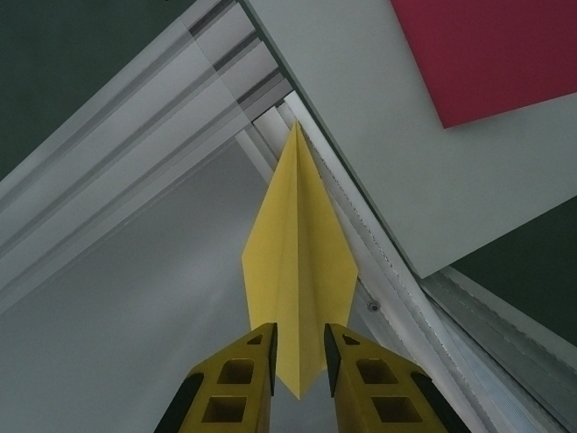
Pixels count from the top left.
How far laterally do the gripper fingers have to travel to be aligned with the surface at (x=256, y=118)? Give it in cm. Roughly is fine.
left 3 centimeters

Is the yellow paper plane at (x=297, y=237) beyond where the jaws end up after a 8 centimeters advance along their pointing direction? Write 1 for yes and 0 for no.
0

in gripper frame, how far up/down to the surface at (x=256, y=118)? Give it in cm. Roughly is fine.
up 8 centimeters

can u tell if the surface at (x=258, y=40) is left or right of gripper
left

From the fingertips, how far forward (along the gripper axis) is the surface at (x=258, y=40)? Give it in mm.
around 145 millimeters

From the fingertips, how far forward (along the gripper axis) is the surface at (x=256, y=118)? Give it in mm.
around 121 millimeters

